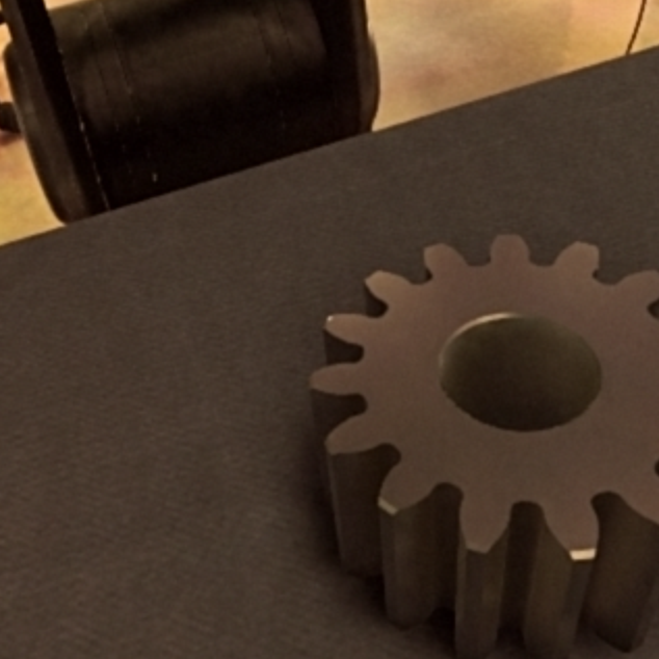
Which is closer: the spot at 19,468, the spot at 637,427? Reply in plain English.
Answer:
Closer: the spot at 637,427
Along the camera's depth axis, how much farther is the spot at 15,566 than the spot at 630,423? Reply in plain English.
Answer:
Close to 21 millimetres.
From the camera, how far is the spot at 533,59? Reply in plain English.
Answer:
It's about 1799 millimetres away.
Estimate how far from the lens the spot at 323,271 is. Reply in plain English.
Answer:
It's about 146 millimetres away.
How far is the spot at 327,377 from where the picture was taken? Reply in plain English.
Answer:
Looks like 98 millimetres.
